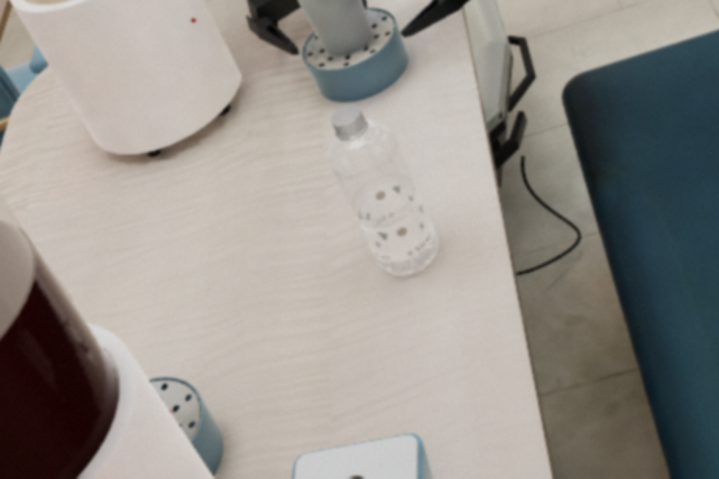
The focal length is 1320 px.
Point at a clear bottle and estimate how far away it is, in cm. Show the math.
Pixel: (379, 163)
Edges: (355, 213), (413, 184)
Span in the image = √((413 − 355)² + (213 − 184)²) = 65 px
Actual span ≈ 6.0 cm
Depth = focal length × actual span ÷ span in the image = 1320 × 6.0 ÷ 65 = 121.8 cm
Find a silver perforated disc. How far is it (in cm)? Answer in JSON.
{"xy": [361, 55], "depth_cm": 152.4}
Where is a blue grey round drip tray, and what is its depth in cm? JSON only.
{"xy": [340, 83], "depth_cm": 152.7}
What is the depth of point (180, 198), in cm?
152.3
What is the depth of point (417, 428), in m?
1.13
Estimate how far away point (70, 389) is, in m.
0.89
